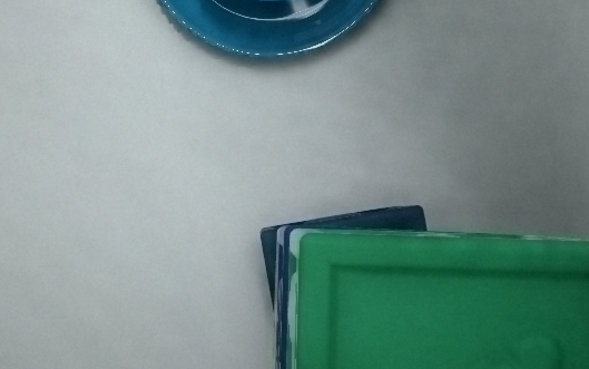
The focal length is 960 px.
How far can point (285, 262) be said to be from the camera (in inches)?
8.40

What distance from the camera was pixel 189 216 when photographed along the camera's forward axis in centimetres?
36.6

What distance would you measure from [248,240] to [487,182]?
3.66 inches

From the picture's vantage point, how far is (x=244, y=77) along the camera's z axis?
0.37 m

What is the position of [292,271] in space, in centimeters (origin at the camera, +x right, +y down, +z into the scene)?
(-0.1, 1.9, 20.8)

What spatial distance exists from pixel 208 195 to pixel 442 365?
0.704 ft

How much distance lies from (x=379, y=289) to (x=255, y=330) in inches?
8.25

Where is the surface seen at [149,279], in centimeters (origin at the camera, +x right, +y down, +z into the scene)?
(-5.5, 3.6, 36.5)

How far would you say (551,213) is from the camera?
37.1cm

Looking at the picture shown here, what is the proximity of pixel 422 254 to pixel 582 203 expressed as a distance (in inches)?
9.00

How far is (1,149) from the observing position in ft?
1.20

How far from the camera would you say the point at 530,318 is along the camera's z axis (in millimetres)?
162

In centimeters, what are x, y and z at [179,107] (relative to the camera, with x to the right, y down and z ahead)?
(-4.4, -3.0, 36.8)

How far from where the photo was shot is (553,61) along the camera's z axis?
0.37 m

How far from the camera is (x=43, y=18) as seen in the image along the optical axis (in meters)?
0.37

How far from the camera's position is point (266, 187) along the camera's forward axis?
0.37m
